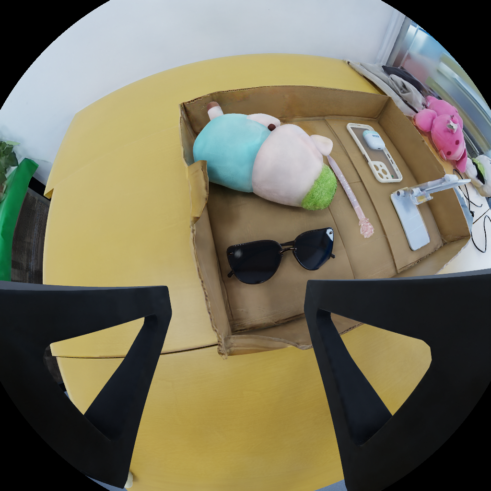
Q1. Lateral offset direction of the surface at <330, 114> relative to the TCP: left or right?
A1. right

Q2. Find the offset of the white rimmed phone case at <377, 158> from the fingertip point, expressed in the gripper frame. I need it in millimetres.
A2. right: 266 mm; up: 145 mm; forward: 254 mm

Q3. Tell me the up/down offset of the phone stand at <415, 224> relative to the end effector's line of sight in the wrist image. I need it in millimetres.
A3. up: 21 mm

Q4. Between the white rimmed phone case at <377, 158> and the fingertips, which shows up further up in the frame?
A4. the white rimmed phone case at <377, 158>

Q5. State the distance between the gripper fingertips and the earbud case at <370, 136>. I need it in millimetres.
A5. approximately 407 mm

